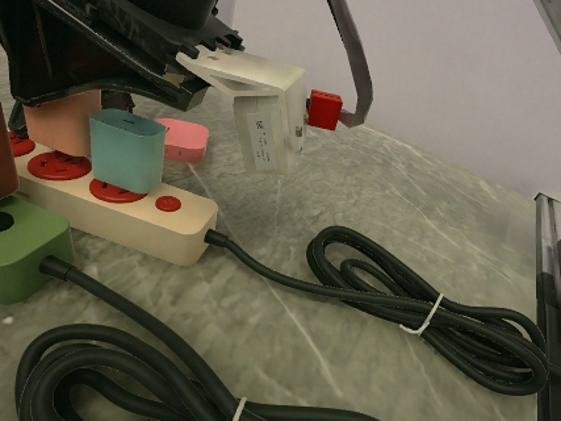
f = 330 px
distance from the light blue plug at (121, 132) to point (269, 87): 10.9 centimetres
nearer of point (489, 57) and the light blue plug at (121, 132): The light blue plug at (121, 132)
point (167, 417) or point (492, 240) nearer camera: Point (167, 417)
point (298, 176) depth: 37.7 centimetres
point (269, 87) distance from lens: 14.7 centimetres
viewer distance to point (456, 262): 31.4 centimetres
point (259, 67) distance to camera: 16.4 centimetres
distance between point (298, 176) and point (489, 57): 41.4 centimetres
